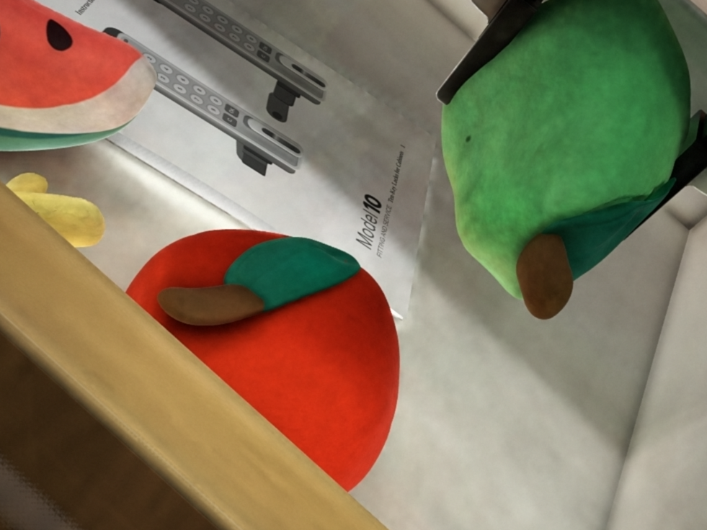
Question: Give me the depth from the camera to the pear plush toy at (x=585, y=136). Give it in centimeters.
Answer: 22.7 cm

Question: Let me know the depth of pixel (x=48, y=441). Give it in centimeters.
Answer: 12.9 cm

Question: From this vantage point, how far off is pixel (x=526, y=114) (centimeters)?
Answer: 23.8 cm

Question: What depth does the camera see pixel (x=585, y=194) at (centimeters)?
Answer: 21.8 cm

